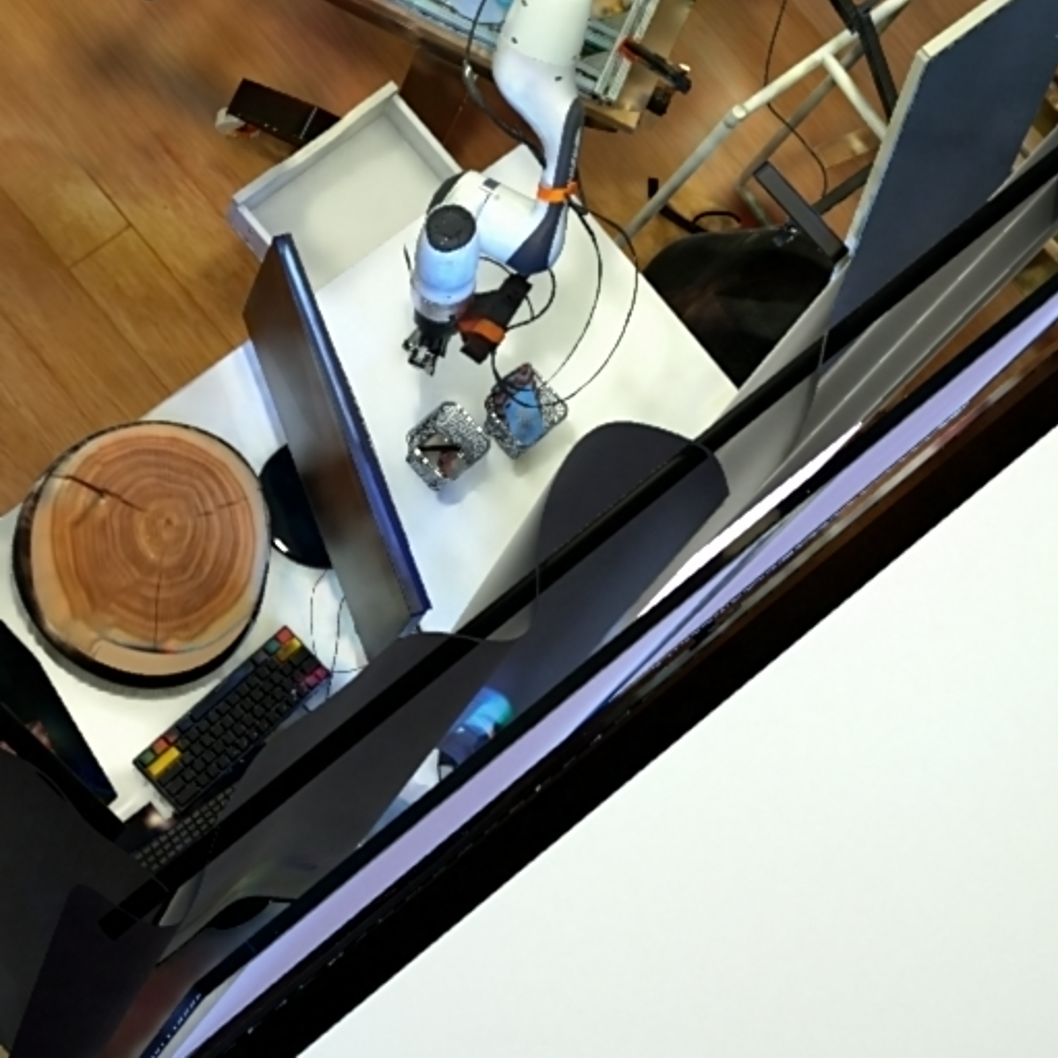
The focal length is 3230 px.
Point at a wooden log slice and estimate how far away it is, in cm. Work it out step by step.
Location: (172, 555)
Edge pixels: (141, 420), (141, 688)
Apparent size = 688 - 420 = 268 px
True size ~ 39.0 cm
Depth = focal length * true size / apparent size = 3230 * 39.0 / 268 = 470.0 cm
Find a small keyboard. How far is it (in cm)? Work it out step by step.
Location: (220, 748)
Edge pixels: (155, 788), (310, 651)
Apparent size = sqrt((310 - 155)**2 + (788 - 651)**2) = 207 px
True size ~ 29.3 cm
Depth = focal length * true size / apparent size = 3230 * 29.3 / 207 = 457.2 cm
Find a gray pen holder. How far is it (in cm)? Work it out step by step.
Location: (429, 475)
Edge pixels: (413, 469), (474, 418)
Apparent size = sqrt((474 - 413)**2 + (469 - 418)**2) = 80 px
True size ~ 12.1 cm
Depth = focal length * true size / apparent size = 3230 * 12.1 / 80 = 488.5 cm
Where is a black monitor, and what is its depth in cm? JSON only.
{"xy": [348, 502], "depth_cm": 438.2}
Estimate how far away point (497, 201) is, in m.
4.368
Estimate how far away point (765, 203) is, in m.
5.838
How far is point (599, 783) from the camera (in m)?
5.437
